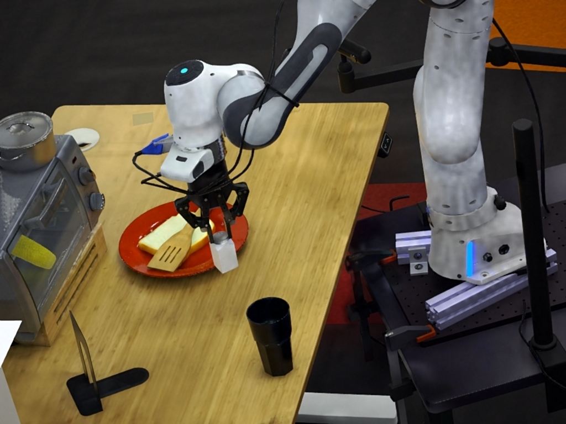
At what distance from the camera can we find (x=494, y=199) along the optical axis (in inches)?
145.07

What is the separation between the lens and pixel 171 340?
365.3cm

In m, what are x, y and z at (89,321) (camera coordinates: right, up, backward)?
(-0.364, -0.206, -3.740)

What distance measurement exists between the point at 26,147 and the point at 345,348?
1402 millimetres

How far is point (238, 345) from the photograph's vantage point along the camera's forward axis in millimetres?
3613

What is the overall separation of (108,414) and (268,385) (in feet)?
0.95

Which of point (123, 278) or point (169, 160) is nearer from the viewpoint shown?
point (169, 160)

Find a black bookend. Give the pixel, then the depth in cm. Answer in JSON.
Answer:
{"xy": [89, 406], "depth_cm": 353.5}

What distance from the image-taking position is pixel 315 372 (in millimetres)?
4810

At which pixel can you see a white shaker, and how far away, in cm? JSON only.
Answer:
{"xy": [228, 249], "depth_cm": 357.3}

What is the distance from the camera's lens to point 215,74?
11.076 ft

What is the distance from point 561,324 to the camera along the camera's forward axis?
366.5 centimetres

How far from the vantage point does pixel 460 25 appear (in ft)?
11.22

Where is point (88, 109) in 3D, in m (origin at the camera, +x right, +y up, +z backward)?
(-0.427, 0.227, -4.365)

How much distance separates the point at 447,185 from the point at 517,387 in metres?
0.39

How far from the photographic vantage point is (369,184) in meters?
5.42

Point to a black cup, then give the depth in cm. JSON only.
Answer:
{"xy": [277, 319], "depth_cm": 352.2}

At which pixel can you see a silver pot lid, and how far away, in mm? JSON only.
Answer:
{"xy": [18, 132], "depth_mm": 3750}

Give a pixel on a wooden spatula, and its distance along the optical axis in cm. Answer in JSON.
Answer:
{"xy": [183, 243], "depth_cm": 385.0}

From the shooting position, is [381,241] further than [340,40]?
Yes

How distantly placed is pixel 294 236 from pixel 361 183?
204 mm

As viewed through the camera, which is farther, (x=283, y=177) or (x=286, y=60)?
(x=283, y=177)
